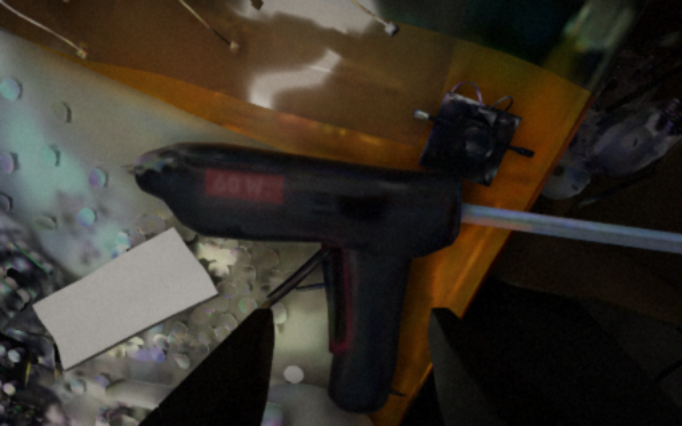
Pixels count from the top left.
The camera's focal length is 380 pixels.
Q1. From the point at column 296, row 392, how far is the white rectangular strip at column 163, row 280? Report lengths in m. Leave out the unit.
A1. 0.116

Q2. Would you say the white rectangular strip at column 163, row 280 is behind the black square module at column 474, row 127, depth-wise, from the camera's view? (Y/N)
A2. Y

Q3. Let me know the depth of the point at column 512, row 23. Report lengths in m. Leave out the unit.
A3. 0.192

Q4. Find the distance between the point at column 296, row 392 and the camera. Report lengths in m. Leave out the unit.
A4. 0.256

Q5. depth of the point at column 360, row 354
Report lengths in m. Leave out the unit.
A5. 0.220

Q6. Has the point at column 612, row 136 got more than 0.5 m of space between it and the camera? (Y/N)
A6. Y

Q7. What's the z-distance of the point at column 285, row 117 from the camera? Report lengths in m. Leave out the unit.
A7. 0.220

